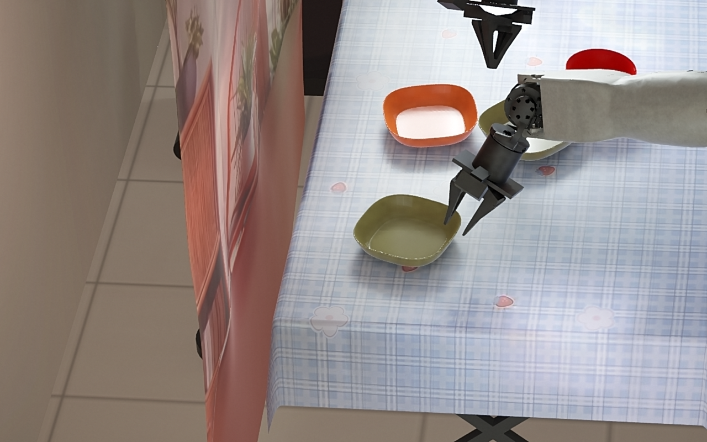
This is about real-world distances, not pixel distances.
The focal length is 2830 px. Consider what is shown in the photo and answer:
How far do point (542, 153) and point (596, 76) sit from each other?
380mm

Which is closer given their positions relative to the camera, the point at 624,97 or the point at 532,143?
the point at 624,97

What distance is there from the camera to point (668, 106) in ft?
12.640

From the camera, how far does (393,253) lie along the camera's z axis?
4167mm

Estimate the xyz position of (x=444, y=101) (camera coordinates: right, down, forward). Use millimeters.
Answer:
(144, -188, 4467)

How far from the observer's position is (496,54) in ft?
14.386

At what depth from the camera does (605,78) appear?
394.2 cm

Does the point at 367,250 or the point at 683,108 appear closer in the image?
the point at 683,108

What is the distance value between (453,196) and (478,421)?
35.5 centimetres

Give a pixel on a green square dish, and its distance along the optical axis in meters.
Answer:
(390, 225), 4.222 meters

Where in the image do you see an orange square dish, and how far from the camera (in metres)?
(414, 120), 4.434 metres

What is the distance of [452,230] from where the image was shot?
419.7cm

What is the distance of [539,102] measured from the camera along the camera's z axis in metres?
4.014

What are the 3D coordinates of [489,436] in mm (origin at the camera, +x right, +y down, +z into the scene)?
(203, 322, 4219)

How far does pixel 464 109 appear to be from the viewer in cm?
444.6

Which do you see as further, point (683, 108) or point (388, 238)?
point (388, 238)

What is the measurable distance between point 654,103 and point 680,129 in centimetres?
5.2

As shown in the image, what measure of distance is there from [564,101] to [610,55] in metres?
0.518

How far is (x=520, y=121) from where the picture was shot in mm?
4019
